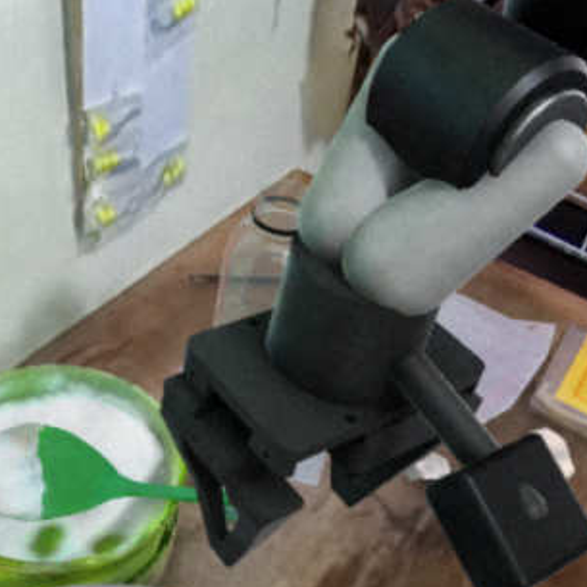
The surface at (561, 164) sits thirty centimetres from the camera.
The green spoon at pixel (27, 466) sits fifty-nine centimetres from the camera.
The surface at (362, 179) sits thirty-three centimetres from the camera.
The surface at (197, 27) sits sixty-seven centimetres from the camera.
